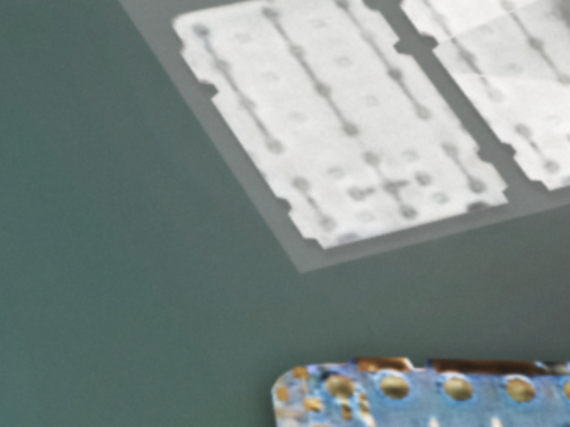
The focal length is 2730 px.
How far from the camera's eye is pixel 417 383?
0.511 metres

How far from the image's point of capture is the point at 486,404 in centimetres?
51.1

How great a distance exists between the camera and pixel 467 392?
0.512 m

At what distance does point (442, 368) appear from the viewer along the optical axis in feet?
1.688

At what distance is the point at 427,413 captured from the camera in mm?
506

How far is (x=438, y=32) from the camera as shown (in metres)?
0.588

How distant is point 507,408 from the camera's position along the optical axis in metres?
0.511

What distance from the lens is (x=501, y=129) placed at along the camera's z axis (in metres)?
0.570

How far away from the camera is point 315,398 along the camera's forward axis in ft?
1.651
